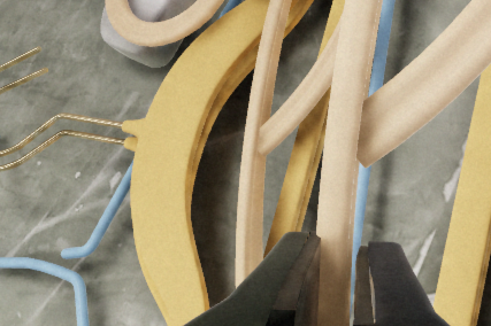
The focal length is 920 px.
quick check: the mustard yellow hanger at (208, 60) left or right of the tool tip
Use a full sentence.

Relative to the gripper, the mustard yellow hanger at (208, 60) is on the left.

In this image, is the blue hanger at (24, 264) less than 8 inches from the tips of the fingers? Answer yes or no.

no

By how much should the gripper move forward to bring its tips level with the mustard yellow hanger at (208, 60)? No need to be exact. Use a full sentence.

In the gripper's forward direction, the gap from the tips to the mustard yellow hanger at (208, 60) measures 6 inches.

